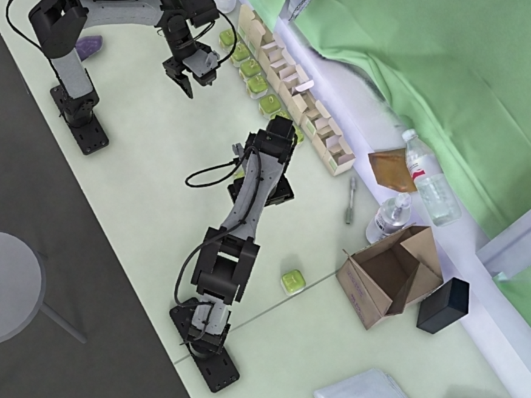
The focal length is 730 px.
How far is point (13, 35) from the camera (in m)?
1.874
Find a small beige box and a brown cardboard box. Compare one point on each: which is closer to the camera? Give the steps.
Small beige box: pixel (275, 50), depth ≈ 186.9 cm
Brown cardboard box: pixel (388, 280), depth ≈ 165.3 cm
Depths: 165.3 < 186.9
Answer: brown cardboard box
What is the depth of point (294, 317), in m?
1.613
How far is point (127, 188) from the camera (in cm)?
171.8
